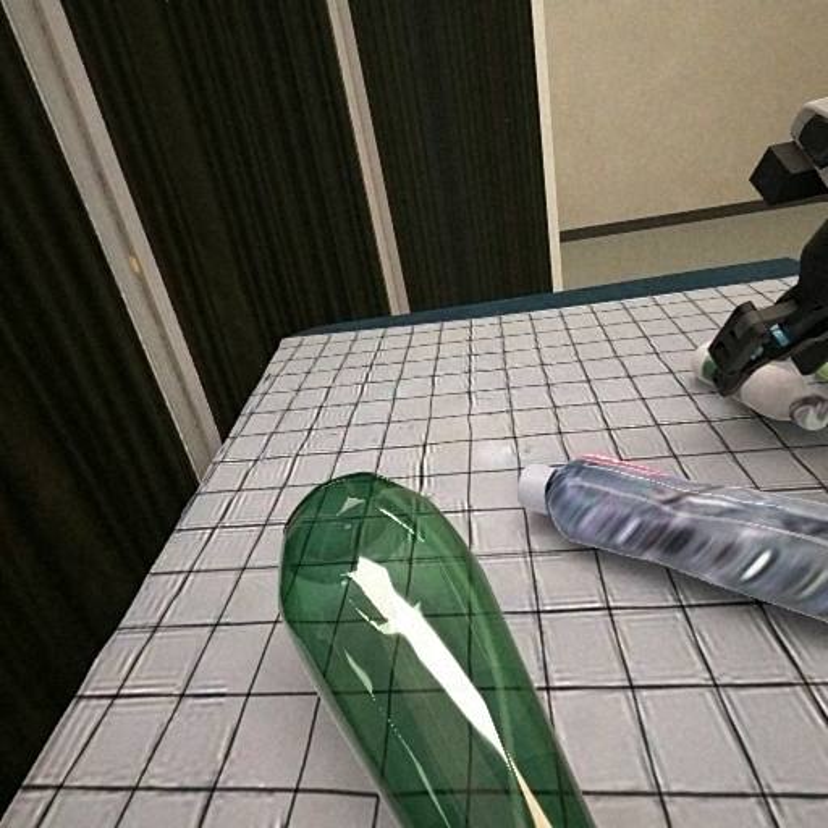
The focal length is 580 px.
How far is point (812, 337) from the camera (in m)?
0.38
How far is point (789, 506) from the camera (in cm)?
29.4
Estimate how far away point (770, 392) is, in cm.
44.2
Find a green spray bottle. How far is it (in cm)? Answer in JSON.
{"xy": [353, 589], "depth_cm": 24.0}
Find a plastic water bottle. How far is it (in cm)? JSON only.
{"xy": [789, 570], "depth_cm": 27.8}
